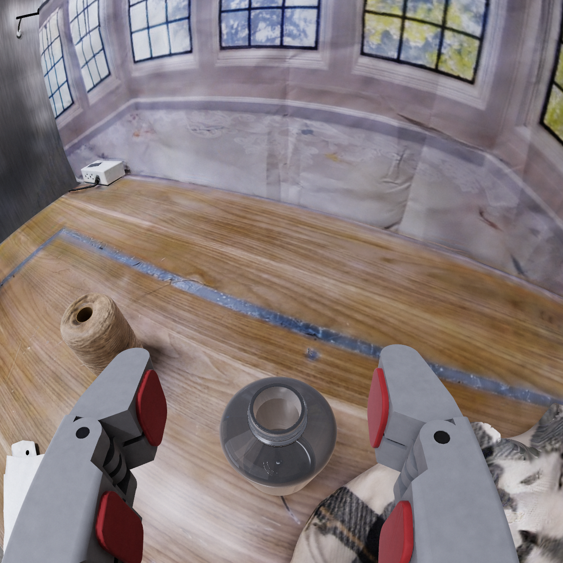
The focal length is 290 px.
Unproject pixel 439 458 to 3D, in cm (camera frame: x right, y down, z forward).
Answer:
(4.7, 5.3, 6.6)

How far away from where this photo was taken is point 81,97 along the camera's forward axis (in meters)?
0.573

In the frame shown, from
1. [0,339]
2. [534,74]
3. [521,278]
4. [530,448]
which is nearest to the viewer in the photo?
[530,448]

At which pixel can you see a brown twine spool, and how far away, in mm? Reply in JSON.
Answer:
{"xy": [92, 322], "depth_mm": 225}

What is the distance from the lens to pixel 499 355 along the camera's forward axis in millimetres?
309

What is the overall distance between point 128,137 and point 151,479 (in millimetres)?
771

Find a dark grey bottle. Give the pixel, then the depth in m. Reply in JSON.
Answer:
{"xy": [265, 433], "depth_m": 0.113}

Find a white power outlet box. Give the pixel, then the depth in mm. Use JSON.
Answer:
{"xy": [107, 172], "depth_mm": 646}

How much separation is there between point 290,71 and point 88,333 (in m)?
0.447

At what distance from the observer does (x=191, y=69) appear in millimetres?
415

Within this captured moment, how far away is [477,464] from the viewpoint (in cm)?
6.0

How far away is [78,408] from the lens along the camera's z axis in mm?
87

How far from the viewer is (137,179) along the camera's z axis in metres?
0.683

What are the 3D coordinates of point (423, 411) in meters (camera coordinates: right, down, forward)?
(0.051, 0.046, 0.087)

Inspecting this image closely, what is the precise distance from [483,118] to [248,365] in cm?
46.4

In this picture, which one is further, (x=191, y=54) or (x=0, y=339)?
(x=191, y=54)

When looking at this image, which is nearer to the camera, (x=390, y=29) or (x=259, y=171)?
(x=390, y=29)

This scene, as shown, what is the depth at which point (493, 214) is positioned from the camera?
37.6 centimetres

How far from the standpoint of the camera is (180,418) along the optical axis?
267mm

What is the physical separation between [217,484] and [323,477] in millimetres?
100
